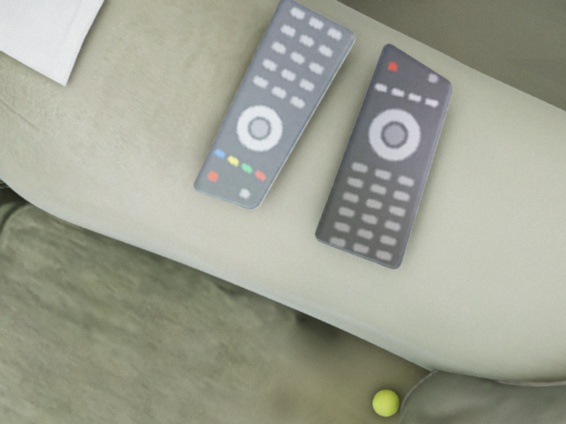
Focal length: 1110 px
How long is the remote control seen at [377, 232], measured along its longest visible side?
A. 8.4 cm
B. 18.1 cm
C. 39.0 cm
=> B
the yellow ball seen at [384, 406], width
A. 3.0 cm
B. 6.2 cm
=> A
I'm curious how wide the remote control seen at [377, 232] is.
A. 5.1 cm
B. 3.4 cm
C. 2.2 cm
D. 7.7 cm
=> D
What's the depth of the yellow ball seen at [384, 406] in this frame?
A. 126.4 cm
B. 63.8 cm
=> A
